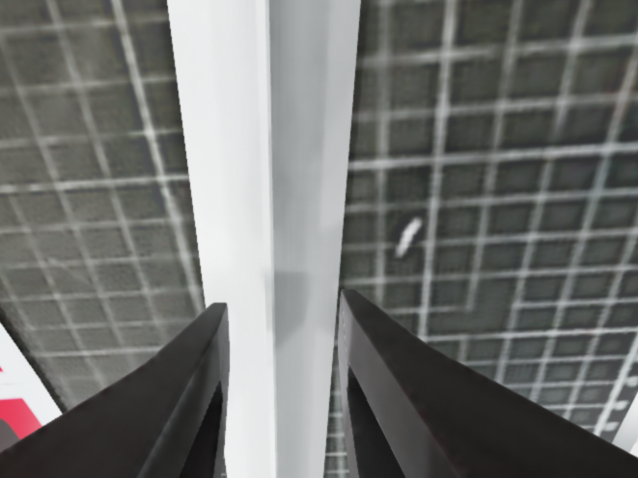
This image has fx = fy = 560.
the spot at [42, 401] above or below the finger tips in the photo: Below.
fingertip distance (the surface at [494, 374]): 6.4 centimetres.
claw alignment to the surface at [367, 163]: Right: 1.5 centimetres, up: 3.0 centimetres.
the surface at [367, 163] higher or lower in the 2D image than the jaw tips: Higher.
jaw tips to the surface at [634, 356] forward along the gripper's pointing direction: 1.7 centimetres.
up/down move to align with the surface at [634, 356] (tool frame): Down: 2.3 centimetres.
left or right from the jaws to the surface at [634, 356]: Right.
